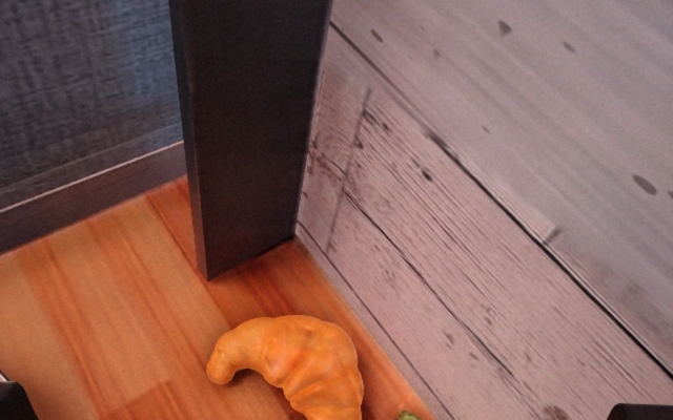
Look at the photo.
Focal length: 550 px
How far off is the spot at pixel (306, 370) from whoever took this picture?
~203 millimeters.

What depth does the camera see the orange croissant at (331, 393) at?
~201 millimeters.

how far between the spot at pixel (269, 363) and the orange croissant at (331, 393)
~26 millimeters.

